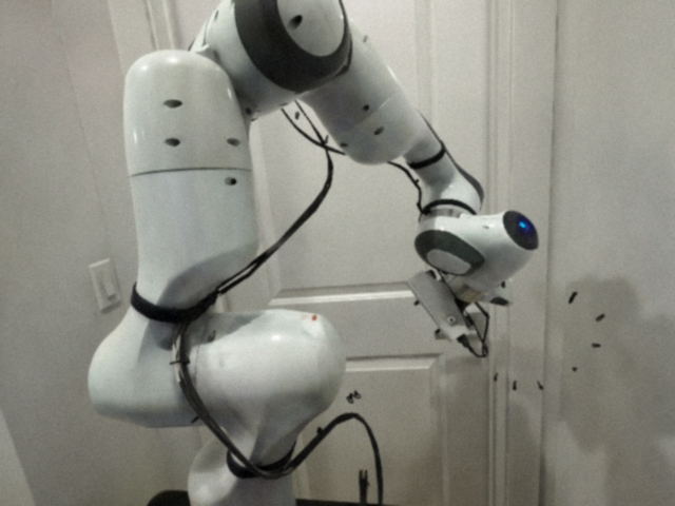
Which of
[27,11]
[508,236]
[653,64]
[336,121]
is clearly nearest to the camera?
[336,121]

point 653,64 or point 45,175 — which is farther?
point 45,175

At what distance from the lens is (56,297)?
0.76 meters

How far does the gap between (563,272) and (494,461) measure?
2.021 ft

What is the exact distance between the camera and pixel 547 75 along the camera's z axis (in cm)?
75.3

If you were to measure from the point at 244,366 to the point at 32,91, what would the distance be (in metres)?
0.82

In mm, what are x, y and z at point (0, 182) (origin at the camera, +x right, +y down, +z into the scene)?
(-623, -130, 666)

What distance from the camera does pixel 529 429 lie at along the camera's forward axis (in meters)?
0.96

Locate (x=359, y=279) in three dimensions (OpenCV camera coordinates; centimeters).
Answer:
(6.0, 7.5, 100.7)

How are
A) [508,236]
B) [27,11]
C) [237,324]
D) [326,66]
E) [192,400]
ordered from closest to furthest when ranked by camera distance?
[192,400]
[326,66]
[237,324]
[508,236]
[27,11]

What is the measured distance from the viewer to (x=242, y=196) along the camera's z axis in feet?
1.06

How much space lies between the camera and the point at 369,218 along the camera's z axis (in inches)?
37.93

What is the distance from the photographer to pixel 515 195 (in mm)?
816

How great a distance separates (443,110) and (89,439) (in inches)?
44.63

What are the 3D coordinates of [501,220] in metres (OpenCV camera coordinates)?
(0.245, -0.048, 0.537)

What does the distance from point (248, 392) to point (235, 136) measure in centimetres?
22.5

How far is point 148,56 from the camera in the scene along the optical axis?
294 mm

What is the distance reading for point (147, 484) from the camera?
100.4 cm

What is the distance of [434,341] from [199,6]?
1.05m

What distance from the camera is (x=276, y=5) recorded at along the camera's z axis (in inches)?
10.99

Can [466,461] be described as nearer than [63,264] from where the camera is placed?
No

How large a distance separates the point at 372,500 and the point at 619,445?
2.557 ft

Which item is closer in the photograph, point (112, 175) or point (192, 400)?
point (192, 400)
